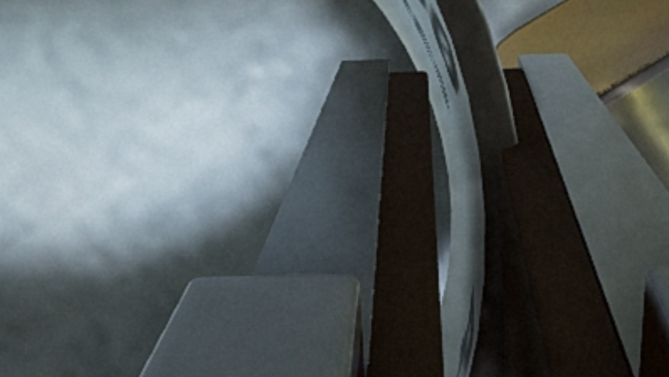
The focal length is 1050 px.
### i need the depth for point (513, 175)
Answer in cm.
6.0 cm

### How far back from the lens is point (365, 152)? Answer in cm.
6.3 cm

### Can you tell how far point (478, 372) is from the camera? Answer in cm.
6.4 cm

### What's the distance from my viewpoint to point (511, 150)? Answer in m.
0.064 m

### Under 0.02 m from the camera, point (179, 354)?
no

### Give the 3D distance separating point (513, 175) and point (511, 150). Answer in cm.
0.4 cm

